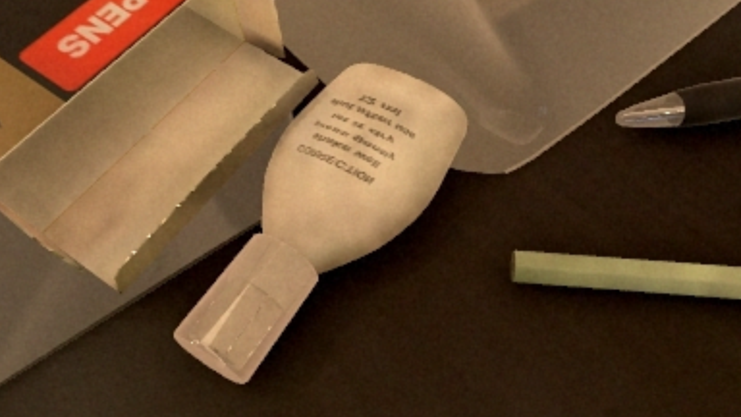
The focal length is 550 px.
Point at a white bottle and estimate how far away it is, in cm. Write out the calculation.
Location: (346, 138)
Edges: (295, 119), (420, 212)
Size in the image = √((420 - 295)² + (212 - 119)²) = 156 px
True size ≈ 3.6 cm
Distance = focal length × true size / size in the image = 550 × 3.6 / 156 = 12.7 cm
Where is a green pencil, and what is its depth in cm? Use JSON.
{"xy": [674, 280], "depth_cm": 11.7}
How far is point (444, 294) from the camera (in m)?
0.123
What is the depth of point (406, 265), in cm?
12.7
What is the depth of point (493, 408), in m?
0.109
